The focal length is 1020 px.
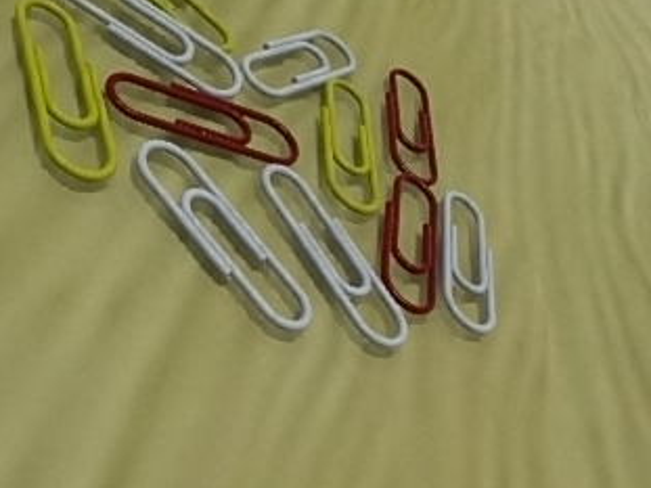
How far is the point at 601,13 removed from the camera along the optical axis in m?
0.268

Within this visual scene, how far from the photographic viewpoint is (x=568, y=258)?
6.71 inches

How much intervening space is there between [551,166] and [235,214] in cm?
8.7

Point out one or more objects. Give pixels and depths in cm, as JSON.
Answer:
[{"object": "red paper clip", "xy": [187, 97], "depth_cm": 12.9}, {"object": "yellow paper clip", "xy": [86, 82], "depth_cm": 11.8}, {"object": "white paper clip", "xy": [302, 78], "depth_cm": 14.9}]

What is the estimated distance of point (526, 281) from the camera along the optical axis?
15.7cm

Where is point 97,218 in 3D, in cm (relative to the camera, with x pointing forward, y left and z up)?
(10.9, 2.5, 0.3)

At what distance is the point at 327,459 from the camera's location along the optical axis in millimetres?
107

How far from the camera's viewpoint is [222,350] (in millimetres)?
108

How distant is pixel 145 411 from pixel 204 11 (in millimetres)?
68

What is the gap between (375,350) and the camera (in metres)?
0.124

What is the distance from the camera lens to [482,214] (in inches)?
6.37

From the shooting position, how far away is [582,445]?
13.8 centimetres

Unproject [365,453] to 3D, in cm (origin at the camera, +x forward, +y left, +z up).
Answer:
(11.1, -0.4, -2.3)

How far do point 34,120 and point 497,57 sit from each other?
0.117 m
